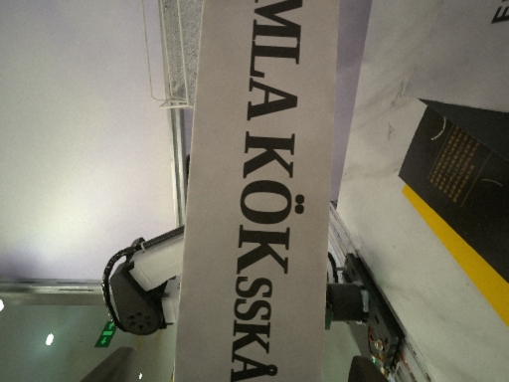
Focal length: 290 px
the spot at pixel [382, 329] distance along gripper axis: 262 millimeters
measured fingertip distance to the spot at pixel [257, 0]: 105 millimeters
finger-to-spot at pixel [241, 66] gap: 89 millimeters
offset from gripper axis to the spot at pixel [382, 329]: 187 millimeters to the right, then 270 millimeters down
